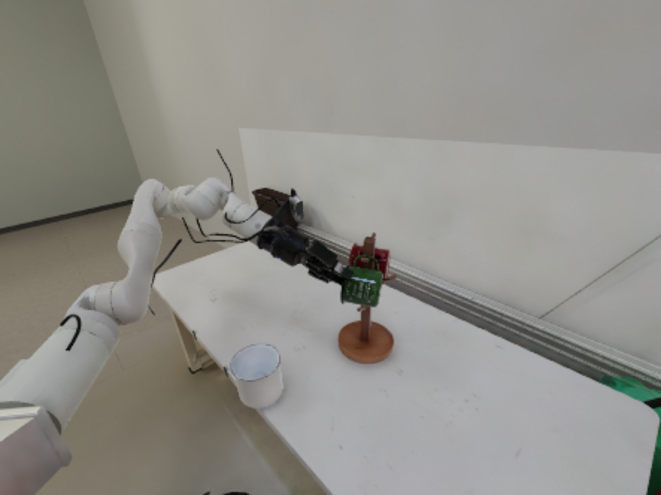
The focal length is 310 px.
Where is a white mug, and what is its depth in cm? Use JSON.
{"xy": [261, 364], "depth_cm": 75.0}
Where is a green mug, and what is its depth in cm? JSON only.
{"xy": [360, 292], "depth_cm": 64.7}
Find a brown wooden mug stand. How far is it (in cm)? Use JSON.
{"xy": [360, 334], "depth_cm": 81.2}
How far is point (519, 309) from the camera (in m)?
0.982
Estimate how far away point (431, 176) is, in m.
1.042
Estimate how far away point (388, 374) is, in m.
0.745
